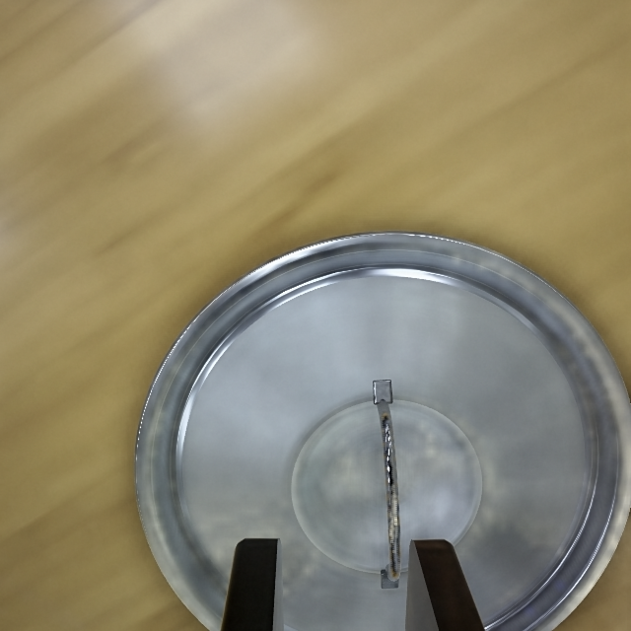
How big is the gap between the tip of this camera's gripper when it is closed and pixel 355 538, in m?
0.051

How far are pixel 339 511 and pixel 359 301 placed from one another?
5.4cm

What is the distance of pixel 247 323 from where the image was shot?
141 mm

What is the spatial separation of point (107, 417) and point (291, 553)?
5.6cm

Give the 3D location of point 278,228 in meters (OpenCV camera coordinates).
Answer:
(-0.008, -0.020, 0.137)

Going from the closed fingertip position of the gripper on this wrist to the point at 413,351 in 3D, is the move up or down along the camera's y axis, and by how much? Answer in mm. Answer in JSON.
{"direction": "up", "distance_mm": 38}

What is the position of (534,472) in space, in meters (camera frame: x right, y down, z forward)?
(0.053, 0.038, 0.145)

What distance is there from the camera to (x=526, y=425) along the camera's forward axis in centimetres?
14.2

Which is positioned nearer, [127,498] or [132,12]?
[132,12]

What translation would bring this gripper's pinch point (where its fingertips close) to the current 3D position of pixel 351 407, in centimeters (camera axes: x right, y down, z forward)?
(0.3, -2.5, 3.8)

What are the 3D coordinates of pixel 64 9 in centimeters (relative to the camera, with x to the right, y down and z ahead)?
(-5.3, -6.4, 12.6)

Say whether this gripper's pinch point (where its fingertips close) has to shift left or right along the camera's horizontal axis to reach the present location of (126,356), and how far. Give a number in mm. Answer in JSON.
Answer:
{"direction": "left", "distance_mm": 50}

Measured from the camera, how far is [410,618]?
0.317 ft

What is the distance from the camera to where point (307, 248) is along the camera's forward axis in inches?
5.20

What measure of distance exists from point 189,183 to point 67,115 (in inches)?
1.17

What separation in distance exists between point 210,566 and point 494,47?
0.141 meters

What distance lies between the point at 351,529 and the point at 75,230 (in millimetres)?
98

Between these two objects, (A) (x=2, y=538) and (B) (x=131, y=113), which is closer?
(B) (x=131, y=113)

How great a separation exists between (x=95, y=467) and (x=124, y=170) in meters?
0.074

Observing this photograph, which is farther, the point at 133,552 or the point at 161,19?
the point at 133,552

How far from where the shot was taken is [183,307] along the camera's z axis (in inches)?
5.54

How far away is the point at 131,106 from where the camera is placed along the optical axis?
13.0 centimetres

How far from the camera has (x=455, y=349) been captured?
0.454 ft

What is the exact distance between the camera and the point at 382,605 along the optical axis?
15.3cm

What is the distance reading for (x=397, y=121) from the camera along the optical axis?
0.131 metres
